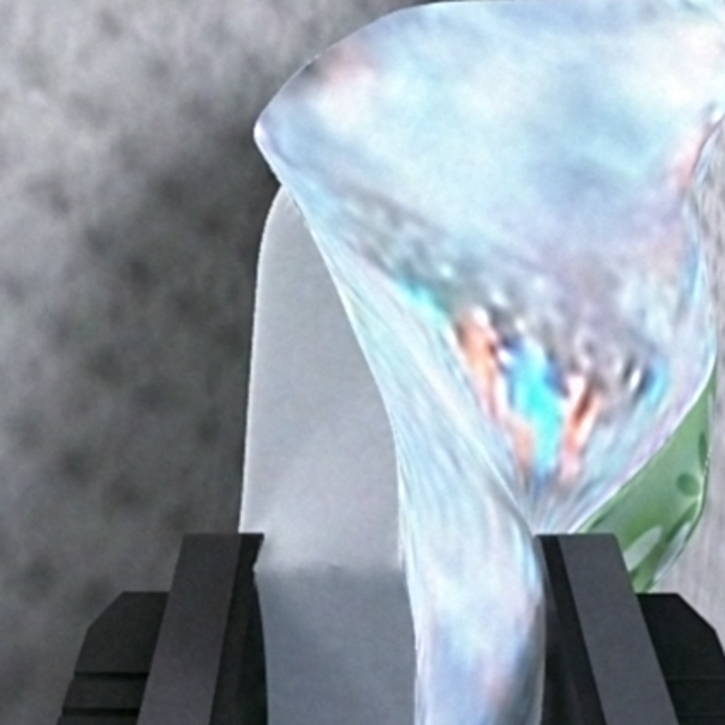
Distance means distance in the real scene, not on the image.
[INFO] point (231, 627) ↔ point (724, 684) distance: 0.038 m
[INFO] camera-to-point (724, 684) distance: 0.108 m
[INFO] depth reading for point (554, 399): 0.147 m
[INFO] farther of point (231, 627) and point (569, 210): point (569, 210)
